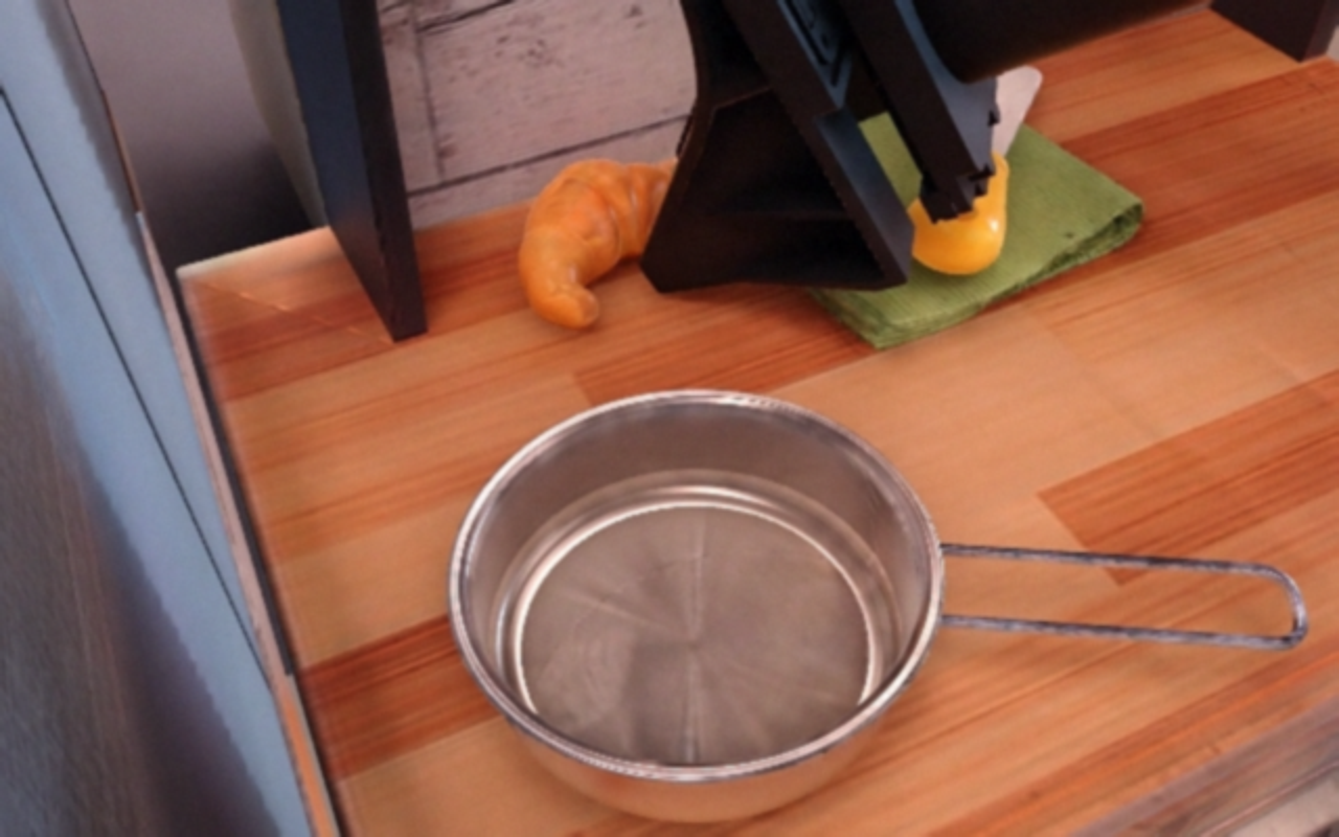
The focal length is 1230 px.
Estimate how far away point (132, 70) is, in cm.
148.1
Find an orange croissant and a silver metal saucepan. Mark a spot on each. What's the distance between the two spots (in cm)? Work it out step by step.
Orange croissant: pixel (605, 197), depth ≈ 34.8 cm
Silver metal saucepan: pixel (731, 672), depth ≈ 26.2 cm
Offset across the image ≈ 12.0 cm
Depth offset = 34.8 − 26.2 = 8.6 cm
Straight-line distance = √(offset across the image² + depth offset²) = √(12.0² + 8.6²) = 14.8 cm
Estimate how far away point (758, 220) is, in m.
0.31
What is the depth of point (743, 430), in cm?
28.2
